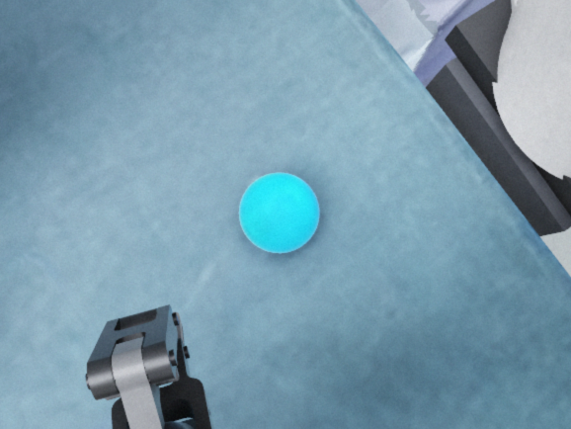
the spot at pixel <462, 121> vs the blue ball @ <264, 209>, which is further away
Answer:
spot at pixel <462, 121>
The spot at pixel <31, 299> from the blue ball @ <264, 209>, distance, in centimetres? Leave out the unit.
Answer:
16.8
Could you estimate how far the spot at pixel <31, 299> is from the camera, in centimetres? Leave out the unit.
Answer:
40.5
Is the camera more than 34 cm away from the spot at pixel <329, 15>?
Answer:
yes
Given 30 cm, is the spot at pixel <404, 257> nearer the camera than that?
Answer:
no
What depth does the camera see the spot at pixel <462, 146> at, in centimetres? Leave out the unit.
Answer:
43.9
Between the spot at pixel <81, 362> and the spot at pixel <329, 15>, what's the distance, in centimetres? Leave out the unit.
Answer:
28.9
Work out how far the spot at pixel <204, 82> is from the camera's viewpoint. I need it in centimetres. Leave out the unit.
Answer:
43.2
